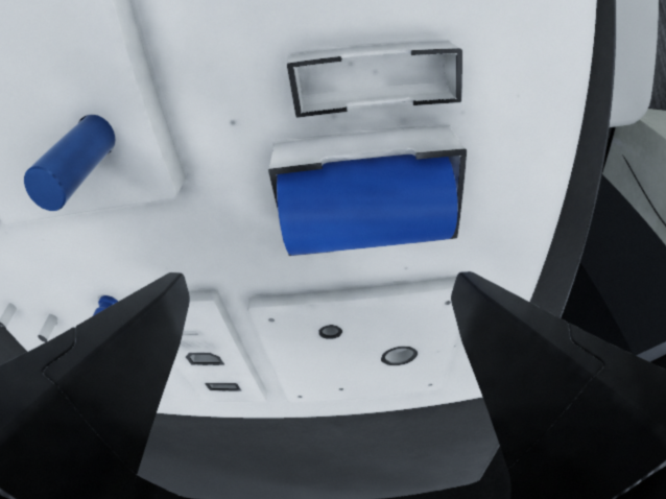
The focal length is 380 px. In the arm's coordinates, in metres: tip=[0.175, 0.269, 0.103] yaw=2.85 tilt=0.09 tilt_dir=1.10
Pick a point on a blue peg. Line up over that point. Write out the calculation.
Blue peg: pixel (48, 184)
Spot straight below the gripper: (321, 224)
Error right in the picture ≈ -0.078 m
Error up in the picture ≈ 0.028 m
Picture right, in the arm's axes = (cos(yaw), sin(yaw)) = (cos(2.85), sin(2.85)) = (-0.958, 0.287)
Picture up, in the arm's axes = (-sin(yaw), cos(yaw)) = (-0.287, -0.958)
Move = error right × picture right + error up × picture up = -0.078 × (-0.958, 0.287) + 0.028 × (-0.287, -0.958) = (0.067, -0.049) m
Target = tip + move = (0.175, 0.269) + (0.067, -0.049) = (0.242, 0.220) m
Length of the move = √(0.067² + (-0.049)²) = 0.083 m
Lined up before the move (within 0.02 m)? 0.083 ≥ 0.02, so no
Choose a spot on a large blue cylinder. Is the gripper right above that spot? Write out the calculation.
Large blue cylinder: pixel (414, 191)
Spot straight below the gripper: (321, 224)
Error right in the picture ≈ 0.029 m
Error up in the picture ≈ 0.011 m
Picture right, in the arm's axes = (cos(yaw), sin(yaw)) = (cos(2.85), sin(2.85)) = (-0.958, 0.287)
Picture up, in the arm's axes = (-sin(yaw), cos(yaw)) = (-0.287, -0.958)
Move = error right × picture right + error up × picture up = 0.029 × (-0.958, 0.287) + 0.011 × (-0.287, -0.958) = (-0.031, -0.002) m
Target = tip + move = (0.175, 0.269) + (-0.031, -0.002) = (0.144, 0.267) m
Length of the move = √((-0.031)² + (-0.002)²) = 0.031 m
Lined up (within 0.02 m)? 0.031 ≥ 0.02, so no
